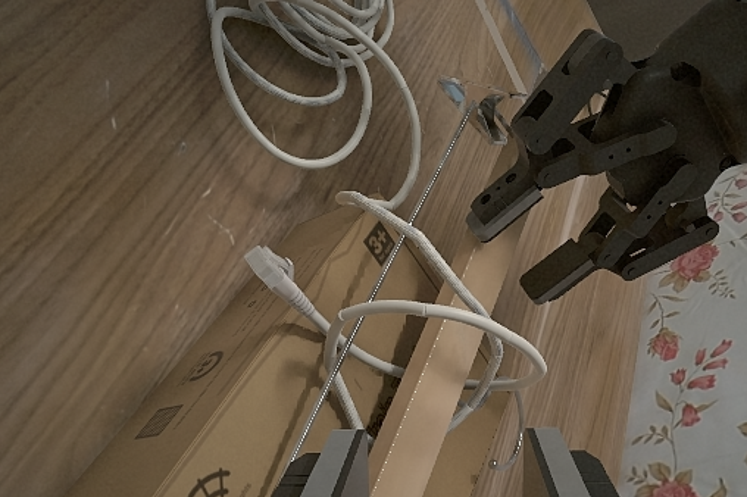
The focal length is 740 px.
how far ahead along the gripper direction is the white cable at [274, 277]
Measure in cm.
12.9 centimeters

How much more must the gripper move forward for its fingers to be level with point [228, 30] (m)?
0.290 meters

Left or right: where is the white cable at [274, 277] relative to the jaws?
left

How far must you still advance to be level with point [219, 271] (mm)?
226 millimeters

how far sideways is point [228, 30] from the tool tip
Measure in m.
left: 0.120 meters

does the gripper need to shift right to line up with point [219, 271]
no

